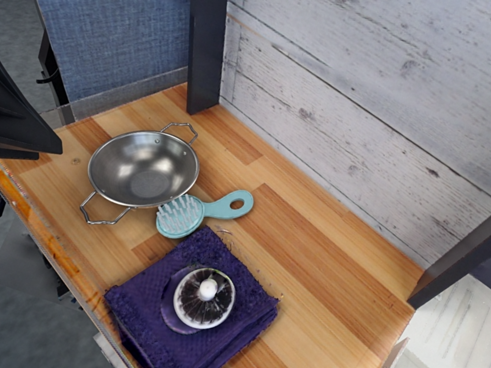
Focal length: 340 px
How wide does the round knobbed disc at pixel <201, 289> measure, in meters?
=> 0.047 meters
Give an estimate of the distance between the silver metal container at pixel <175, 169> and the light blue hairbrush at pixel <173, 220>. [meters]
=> 0.070 meters
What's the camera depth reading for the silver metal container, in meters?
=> 0.357 meters
